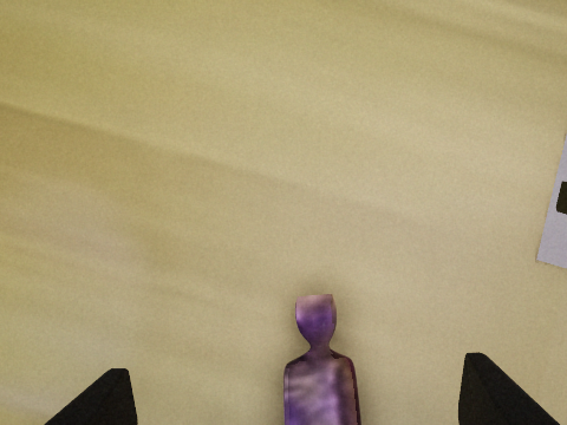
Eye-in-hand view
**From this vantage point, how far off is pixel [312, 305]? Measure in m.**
0.223 m

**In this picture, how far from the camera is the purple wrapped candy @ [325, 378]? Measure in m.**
0.217 m

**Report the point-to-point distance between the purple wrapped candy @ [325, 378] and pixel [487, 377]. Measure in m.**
0.116 m

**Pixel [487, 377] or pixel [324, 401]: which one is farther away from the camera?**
Pixel [324, 401]

